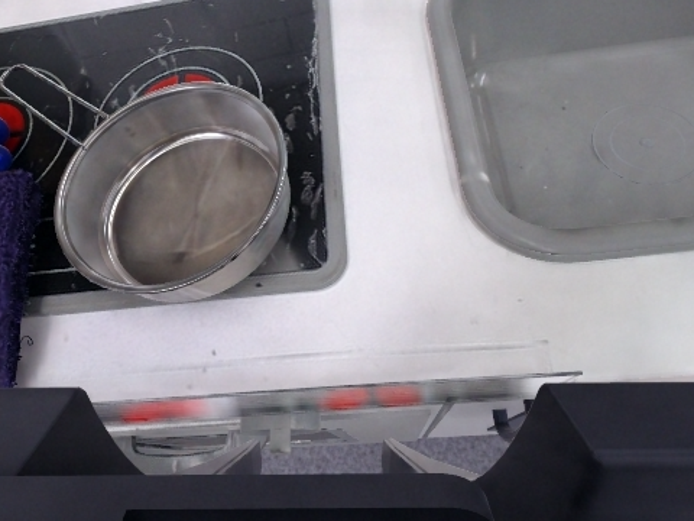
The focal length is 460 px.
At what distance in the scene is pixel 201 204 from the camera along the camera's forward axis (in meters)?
0.21

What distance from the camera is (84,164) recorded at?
19.7 centimetres

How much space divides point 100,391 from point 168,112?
0.416 feet

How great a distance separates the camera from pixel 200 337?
0.623 feet

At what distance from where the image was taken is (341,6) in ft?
0.86

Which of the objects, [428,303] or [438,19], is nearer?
[428,303]

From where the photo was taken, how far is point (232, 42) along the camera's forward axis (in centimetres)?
25.3

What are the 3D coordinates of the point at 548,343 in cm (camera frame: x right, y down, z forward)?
(7.4, 3.1, 17.5)

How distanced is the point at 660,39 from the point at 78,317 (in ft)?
1.21

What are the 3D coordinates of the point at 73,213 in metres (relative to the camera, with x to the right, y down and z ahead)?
(-0.116, -0.020, 0.190)

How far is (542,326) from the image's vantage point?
0.582 feet

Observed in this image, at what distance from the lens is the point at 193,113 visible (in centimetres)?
21.5

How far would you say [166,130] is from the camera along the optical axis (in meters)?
0.22

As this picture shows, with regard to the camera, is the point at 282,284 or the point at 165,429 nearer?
the point at 282,284

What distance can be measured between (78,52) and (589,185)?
12.06 inches

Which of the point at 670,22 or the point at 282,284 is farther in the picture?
the point at 670,22

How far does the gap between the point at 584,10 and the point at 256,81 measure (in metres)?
0.20
